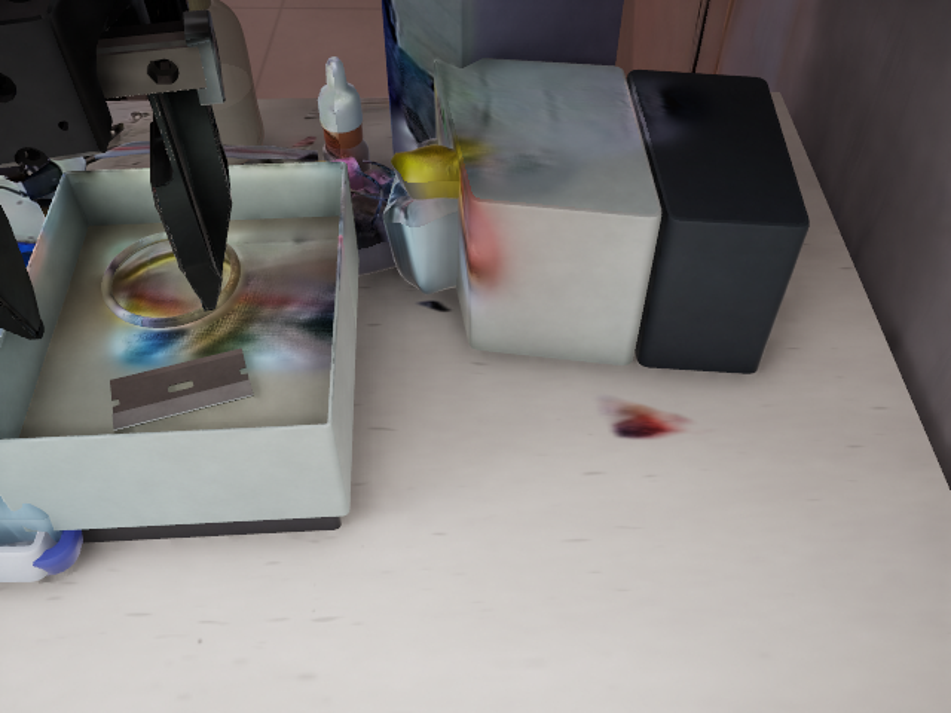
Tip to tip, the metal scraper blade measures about 3 centimetres.
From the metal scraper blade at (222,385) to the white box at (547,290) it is 11 centimetres.
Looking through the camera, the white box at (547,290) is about 30 centimetres away.
